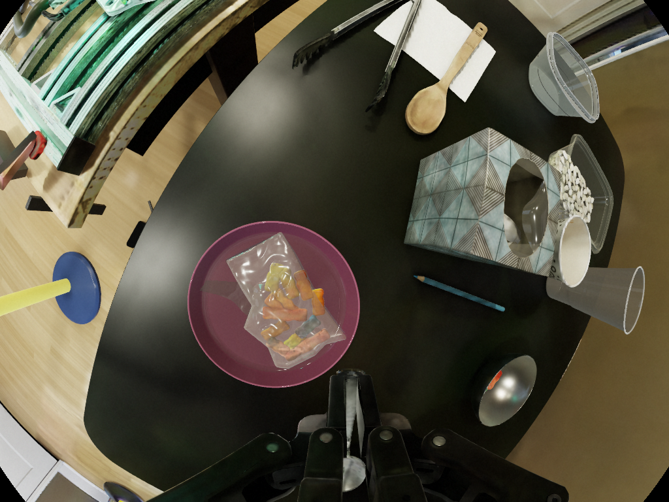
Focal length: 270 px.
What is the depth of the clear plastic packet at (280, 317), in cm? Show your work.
Actual span ~ 13.7 cm
Opposite edges: (235, 254), (310, 358)
Apparent span = sqrt((310 - 235)**2 + (358 - 254)**2) = 128 px
Distance from the camera = focal length * actual span / apparent span = 270 * 13.7 / 128 = 28.9 cm
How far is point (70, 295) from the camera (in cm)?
80.6
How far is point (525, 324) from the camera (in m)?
0.37
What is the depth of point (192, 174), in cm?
27.1
